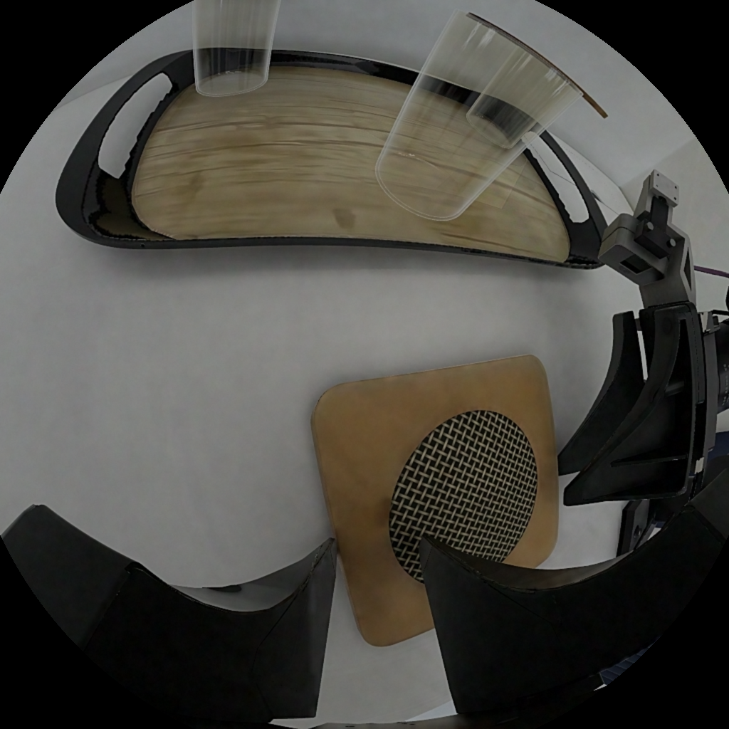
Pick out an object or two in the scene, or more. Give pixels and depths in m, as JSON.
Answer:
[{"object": "clear glass", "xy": [433, 170], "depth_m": 0.112}]

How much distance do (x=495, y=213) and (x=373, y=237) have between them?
0.115m

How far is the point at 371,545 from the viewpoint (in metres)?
0.107

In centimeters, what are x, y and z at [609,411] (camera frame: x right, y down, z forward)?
(16.4, 3.2, 13.2)

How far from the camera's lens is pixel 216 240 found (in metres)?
0.095

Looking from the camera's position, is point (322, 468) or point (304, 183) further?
point (304, 183)

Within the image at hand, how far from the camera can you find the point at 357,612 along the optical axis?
0.319 feet

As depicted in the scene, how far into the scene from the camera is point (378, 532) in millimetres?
109

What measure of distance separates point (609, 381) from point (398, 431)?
5.96 inches

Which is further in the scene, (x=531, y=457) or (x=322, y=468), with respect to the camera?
(x=531, y=457)

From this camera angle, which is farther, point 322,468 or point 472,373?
point 472,373

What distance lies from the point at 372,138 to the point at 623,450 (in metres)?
0.259

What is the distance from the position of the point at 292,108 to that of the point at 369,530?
0.281 meters

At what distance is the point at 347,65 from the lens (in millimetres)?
175

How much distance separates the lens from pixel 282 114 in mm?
141

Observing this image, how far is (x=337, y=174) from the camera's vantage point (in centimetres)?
14.1

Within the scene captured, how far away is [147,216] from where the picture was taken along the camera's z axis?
0.103 m

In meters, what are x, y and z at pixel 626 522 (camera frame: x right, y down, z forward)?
(0.286, 0.173, 0.168)
